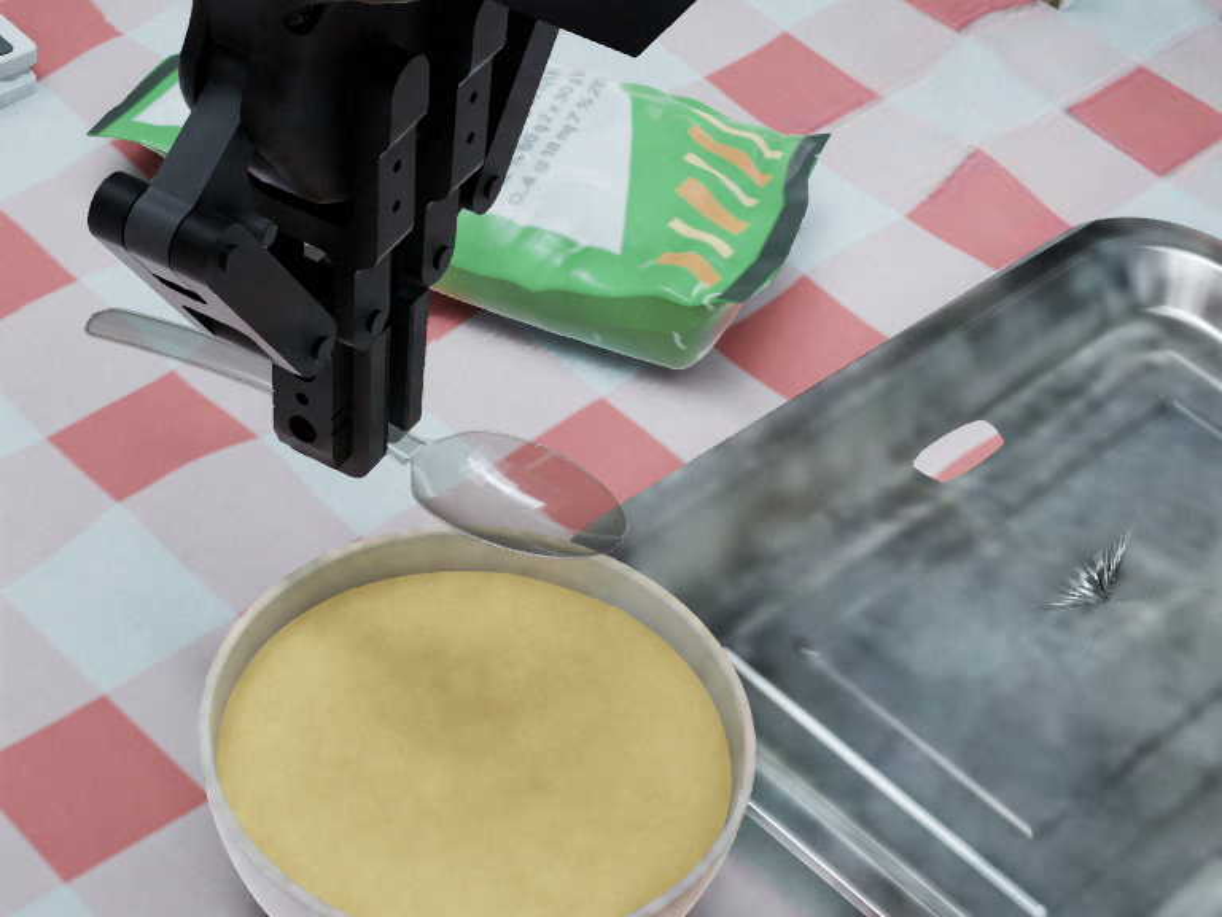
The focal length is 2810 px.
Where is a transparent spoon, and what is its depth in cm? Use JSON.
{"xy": [535, 497], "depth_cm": 55.9}
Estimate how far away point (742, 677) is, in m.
0.666
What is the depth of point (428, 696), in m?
0.597
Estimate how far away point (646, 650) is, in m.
0.613
